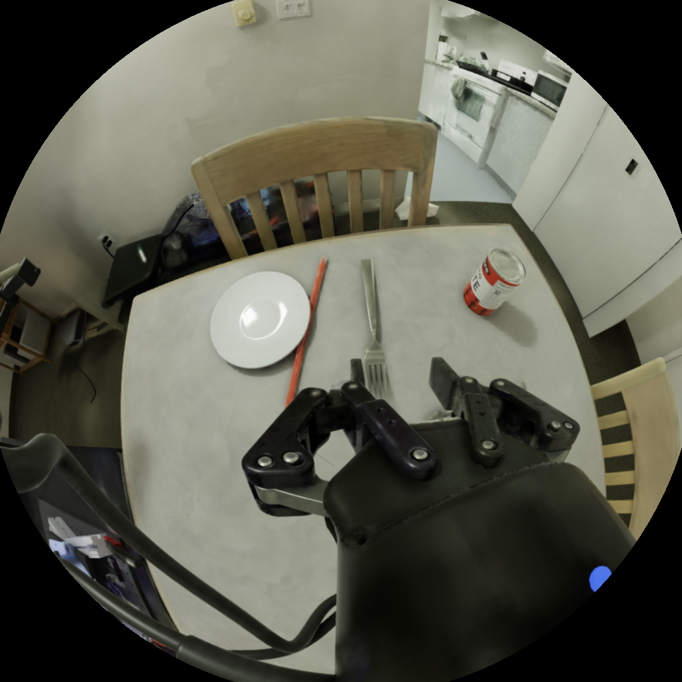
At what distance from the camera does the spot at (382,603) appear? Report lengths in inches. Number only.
0.9

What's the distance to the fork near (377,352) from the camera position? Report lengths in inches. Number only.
11.2

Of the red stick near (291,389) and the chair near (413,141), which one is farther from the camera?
chair

